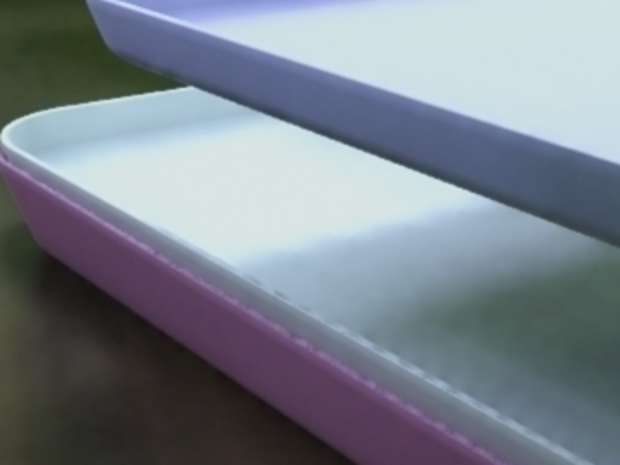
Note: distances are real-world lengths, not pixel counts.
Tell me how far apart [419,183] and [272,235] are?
0.064 metres

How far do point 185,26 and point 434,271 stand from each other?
128 mm

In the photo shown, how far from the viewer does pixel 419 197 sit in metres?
0.389

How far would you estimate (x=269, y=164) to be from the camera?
0.416 meters

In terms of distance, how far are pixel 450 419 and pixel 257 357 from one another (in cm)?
6.7

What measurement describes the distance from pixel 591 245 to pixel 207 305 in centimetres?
11.3

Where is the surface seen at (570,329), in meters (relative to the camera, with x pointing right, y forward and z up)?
(0.061, 0.300, -0.023)

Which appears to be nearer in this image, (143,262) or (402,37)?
(402,37)

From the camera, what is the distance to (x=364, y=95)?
18.8cm

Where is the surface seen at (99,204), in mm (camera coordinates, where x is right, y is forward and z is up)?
(-54, 338, 7)

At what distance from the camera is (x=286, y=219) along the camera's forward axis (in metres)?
0.368

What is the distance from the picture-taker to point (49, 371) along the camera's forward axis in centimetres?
33.0

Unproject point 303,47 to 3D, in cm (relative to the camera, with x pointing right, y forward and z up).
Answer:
(-0.1, 26.6, 3.8)

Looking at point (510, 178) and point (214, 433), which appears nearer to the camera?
point (510, 178)

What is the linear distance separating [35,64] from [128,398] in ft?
1.104

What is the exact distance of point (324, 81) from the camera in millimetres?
196

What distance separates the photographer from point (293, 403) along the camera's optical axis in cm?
29.4

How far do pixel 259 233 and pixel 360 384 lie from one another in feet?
0.349

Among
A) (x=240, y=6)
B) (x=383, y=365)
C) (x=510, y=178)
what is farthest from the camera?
(x=240, y=6)

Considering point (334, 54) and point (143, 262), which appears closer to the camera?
point (334, 54)

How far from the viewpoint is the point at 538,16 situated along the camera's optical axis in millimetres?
298

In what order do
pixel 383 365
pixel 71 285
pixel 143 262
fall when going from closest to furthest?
pixel 383 365 → pixel 143 262 → pixel 71 285

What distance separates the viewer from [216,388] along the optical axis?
1.061 ft
